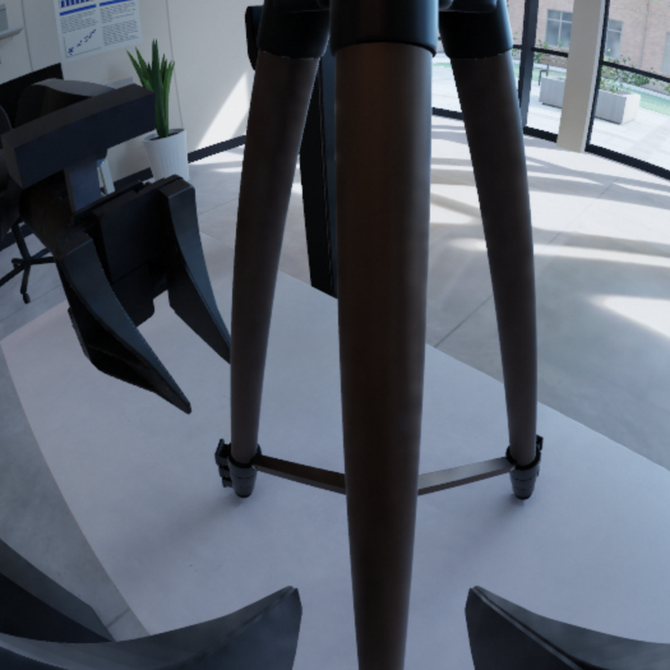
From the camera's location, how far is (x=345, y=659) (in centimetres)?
26.1

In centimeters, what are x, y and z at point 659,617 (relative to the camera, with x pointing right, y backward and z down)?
(25.2, -23.8, 22.6)

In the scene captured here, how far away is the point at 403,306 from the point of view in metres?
0.085

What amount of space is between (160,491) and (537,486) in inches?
13.73

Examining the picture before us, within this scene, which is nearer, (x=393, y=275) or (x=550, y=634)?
(x=550, y=634)

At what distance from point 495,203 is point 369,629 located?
0.149 metres

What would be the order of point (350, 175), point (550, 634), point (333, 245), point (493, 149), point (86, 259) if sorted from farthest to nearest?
point (333, 245)
point (86, 259)
point (493, 149)
point (350, 175)
point (550, 634)

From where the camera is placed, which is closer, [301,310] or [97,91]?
[97,91]

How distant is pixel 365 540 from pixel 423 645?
0.236 meters

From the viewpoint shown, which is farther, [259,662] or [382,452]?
[382,452]

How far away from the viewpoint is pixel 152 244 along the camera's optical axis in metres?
0.267

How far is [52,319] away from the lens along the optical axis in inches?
24.71

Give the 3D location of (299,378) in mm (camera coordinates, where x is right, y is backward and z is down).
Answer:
(-39, -490, 47)

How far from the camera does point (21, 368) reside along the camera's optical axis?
0.541m

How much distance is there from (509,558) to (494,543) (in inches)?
0.74

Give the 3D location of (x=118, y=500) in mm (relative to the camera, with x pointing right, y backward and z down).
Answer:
(-211, -376, 155)

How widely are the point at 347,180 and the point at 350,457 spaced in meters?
0.061

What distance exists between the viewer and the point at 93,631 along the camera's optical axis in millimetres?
770

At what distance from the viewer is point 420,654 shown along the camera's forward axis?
25.8 cm

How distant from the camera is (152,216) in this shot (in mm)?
252

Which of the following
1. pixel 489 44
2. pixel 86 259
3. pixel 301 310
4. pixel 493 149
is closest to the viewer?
pixel 489 44

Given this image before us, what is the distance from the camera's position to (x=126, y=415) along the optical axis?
18.18 inches

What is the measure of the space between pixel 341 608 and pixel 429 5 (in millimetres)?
349
